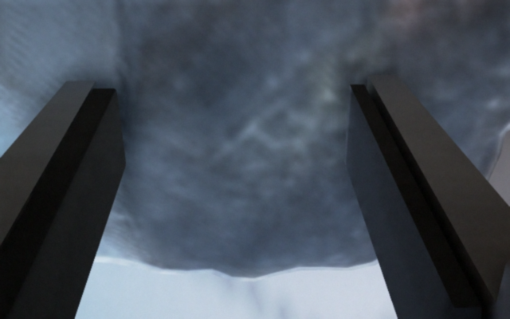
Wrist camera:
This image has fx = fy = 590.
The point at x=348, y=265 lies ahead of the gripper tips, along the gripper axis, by 2 cm.
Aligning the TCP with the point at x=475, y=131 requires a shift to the right.
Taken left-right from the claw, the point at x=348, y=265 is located 2 cm right.
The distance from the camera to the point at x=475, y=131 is 10 cm.
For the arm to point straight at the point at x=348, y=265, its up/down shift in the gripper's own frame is 4 cm down.
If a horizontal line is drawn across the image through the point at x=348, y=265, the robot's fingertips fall above it.
